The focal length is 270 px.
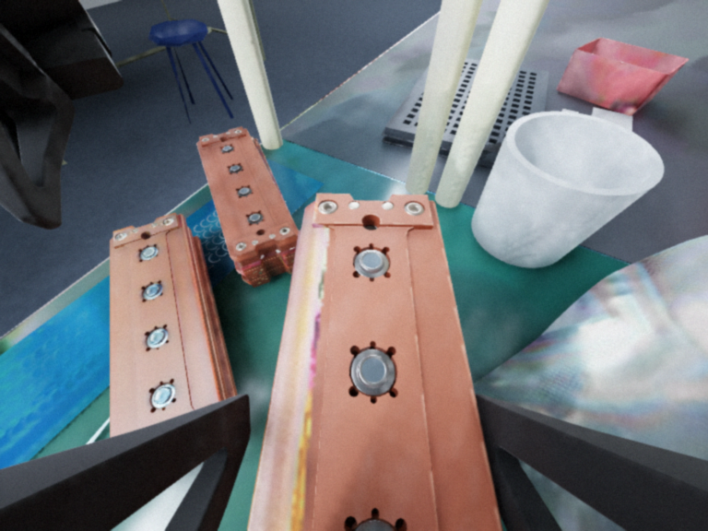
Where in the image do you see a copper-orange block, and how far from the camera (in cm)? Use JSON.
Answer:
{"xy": [245, 216], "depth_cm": 24.3}

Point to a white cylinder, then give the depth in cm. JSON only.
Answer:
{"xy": [548, 163], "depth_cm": 27.1}

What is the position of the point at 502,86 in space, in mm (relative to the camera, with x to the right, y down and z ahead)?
(113, -136, 201)

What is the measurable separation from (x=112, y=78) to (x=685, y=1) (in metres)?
1.441

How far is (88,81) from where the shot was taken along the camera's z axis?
13.7 cm

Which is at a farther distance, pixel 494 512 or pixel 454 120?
pixel 454 120

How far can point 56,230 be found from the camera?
4.272 feet

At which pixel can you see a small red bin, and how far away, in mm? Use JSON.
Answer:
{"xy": [606, 77], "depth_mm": 414}

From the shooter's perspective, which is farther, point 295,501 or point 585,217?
point 585,217

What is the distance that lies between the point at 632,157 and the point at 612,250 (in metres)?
0.101

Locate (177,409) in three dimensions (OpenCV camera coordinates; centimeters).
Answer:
(-10.4, 8.5, 15.6)

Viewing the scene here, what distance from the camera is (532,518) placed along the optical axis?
0.191 ft

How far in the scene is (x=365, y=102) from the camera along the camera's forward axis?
0.454 meters

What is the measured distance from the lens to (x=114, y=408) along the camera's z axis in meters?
0.158

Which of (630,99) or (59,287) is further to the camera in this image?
(59,287)

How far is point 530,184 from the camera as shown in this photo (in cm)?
20.0

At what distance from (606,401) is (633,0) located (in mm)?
1264

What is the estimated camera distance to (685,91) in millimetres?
468

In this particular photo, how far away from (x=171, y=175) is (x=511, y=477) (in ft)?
6.273

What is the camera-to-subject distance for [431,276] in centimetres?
10.1
